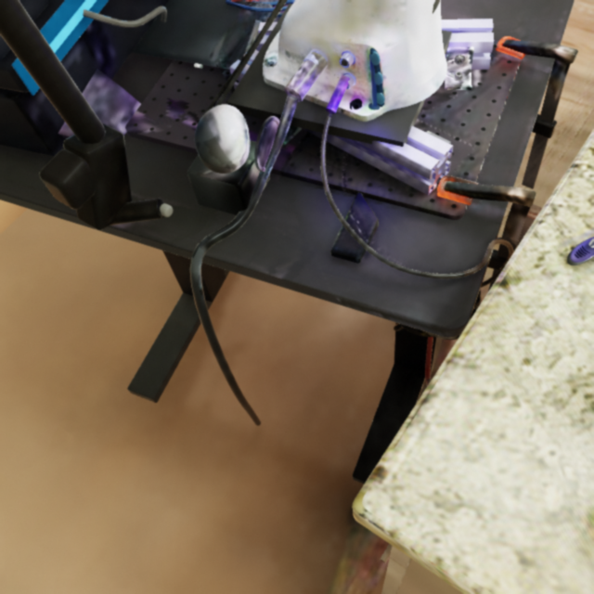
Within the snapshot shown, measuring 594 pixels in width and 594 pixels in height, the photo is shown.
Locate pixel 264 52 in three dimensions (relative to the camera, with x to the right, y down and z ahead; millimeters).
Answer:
(-41, -313, 845)

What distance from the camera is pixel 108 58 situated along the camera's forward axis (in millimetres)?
896

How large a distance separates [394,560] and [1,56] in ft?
2.239

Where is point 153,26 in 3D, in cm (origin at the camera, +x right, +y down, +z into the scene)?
(-21.0, -39.7, 96.7)

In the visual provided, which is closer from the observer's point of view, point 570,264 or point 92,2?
point 570,264

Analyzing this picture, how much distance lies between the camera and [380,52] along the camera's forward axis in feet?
2.316

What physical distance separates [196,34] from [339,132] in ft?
1.029

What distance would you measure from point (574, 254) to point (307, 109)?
1.185 ft

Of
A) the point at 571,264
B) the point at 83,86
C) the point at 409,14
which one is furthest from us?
the point at 83,86

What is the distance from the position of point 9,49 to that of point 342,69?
378 millimetres

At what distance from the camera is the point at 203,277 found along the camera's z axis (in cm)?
143.6

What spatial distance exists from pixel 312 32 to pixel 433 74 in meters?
0.148

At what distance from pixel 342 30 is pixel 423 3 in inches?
3.55

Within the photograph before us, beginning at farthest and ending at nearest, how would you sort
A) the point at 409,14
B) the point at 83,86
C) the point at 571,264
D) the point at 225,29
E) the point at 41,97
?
1. the point at 225,29
2. the point at 83,86
3. the point at 41,97
4. the point at 409,14
5. the point at 571,264

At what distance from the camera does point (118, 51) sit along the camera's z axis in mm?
911

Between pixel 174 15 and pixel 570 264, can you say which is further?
pixel 174 15

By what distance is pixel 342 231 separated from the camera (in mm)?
753

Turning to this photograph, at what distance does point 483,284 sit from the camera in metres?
0.838

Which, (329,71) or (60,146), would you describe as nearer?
(329,71)

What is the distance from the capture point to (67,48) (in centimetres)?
79.4

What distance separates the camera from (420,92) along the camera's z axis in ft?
2.511

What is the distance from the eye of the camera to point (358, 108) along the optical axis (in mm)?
772

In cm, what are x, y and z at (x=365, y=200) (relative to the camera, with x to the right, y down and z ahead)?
(8.0, -11.3, 77.1)
